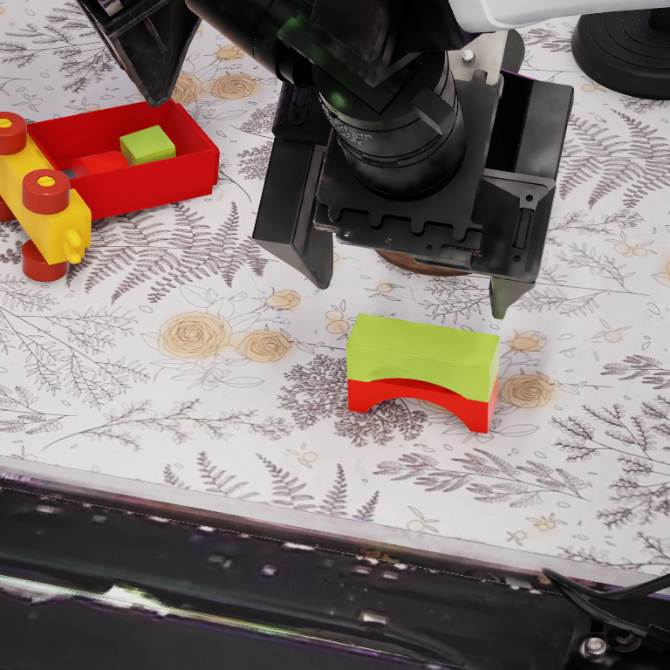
[request] Say the depth of the green block at (433, 347). (Unit: inches) Just the number.
[reply] 42.2
[request] How much distance lies between the point at (133, 643) and the green block at (433, 347), point to point? (Unit: inches) Just the number.
[reply] 8.6
[request] Is the point at (92, 85) or the point at (122, 587) the nearer one?
[reply] point at (122, 587)
[request] farther from camera: the point at (133, 643) or the point at (584, 69)?
[reply] point at (584, 69)
[request] The point at (413, 419) is how far from the camera? (Unit: inches) Just the number.
[reply] 43.4
[request] What distance is the point at (539, 43) from the camera at? (Unit: inches) Just the number.
[reply] 53.7
[request] Measure the point at (122, 587) to the point at (92, 85), straight line. (Unit: inches) Just the number.
[reply] 17.0
[request] the depth at the point at (97, 136)? (Unit: inches) Just the number.
[reply] 49.8
